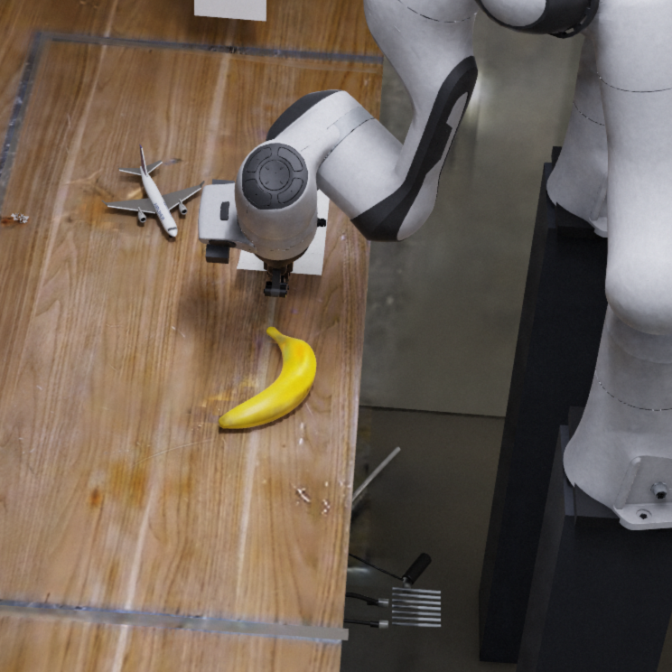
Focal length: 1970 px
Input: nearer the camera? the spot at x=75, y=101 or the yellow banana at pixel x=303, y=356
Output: the yellow banana at pixel x=303, y=356
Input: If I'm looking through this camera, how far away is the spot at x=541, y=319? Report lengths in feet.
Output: approximately 8.6 ft
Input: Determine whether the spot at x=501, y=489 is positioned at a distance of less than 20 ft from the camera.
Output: yes
